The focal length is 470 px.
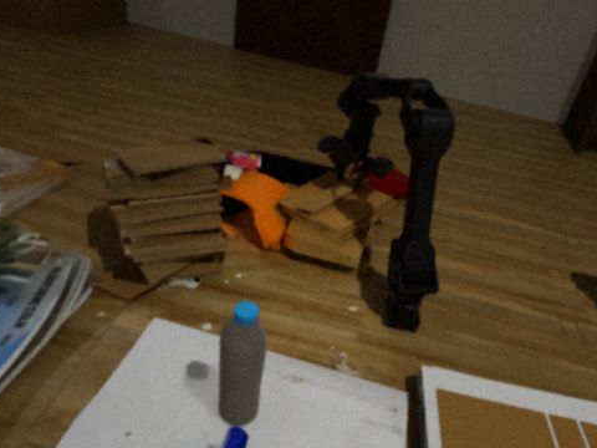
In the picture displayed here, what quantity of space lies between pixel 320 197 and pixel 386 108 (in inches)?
45.64

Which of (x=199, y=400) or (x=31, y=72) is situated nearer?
(x=199, y=400)

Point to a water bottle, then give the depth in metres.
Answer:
(240,398), 0.651 metres

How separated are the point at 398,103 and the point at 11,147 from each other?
5.218 ft

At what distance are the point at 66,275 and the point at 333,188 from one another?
24.15 inches

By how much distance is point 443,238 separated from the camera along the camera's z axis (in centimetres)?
123.8

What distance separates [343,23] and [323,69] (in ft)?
0.835

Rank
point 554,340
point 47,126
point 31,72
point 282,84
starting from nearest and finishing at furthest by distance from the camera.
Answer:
1. point 554,340
2. point 47,126
3. point 31,72
4. point 282,84

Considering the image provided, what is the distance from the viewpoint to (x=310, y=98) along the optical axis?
2.073 m

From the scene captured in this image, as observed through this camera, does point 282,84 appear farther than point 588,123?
Yes

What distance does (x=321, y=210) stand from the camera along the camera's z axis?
1073 mm

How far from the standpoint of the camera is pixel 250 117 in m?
1.780

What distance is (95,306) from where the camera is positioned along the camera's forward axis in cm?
86.5

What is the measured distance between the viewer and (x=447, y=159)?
169.9cm

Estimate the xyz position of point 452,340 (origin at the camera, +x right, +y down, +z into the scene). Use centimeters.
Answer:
(30.4, 23.0, 92.0)

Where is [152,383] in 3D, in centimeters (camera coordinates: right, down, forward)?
(-23.2, 25.4, 74.1)

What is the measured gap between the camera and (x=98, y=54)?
7.197 feet

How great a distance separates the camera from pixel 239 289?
95.9 cm
